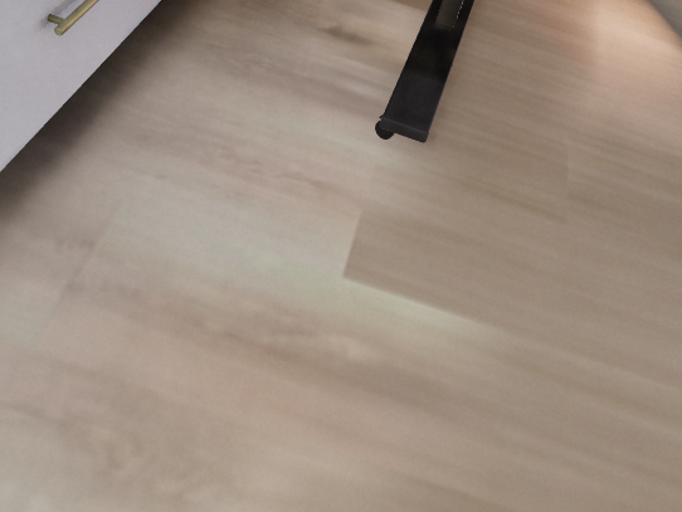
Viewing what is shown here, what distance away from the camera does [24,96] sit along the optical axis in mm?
787

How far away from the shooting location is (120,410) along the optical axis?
30.30 inches

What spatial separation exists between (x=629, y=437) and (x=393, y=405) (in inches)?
11.71

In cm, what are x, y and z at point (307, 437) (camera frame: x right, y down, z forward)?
(-3.6, 19.7, 79.9)

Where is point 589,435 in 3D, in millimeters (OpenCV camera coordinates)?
(298, 214, 879)

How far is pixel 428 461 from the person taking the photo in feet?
2.67

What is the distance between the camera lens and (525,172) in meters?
1.15

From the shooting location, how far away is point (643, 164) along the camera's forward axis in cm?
123.4

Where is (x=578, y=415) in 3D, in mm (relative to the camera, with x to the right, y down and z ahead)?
(290, 194, 893)

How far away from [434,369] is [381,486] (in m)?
0.17

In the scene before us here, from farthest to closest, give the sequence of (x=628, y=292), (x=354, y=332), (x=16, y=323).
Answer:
(x=628, y=292), (x=354, y=332), (x=16, y=323)

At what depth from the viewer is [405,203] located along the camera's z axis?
41.37 inches

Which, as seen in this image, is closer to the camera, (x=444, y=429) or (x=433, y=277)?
(x=444, y=429)

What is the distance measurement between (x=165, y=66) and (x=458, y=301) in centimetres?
58.7

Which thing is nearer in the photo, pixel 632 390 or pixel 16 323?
pixel 16 323

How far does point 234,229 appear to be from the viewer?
0.95m

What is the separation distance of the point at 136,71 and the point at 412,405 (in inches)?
25.96

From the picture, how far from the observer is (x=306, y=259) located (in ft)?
3.11

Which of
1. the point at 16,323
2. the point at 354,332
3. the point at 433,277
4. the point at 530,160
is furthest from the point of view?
the point at 530,160

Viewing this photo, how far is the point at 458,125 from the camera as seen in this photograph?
119.0cm

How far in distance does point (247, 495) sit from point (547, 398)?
38.8 centimetres

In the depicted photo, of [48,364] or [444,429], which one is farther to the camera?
[444,429]

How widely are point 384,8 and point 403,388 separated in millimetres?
807
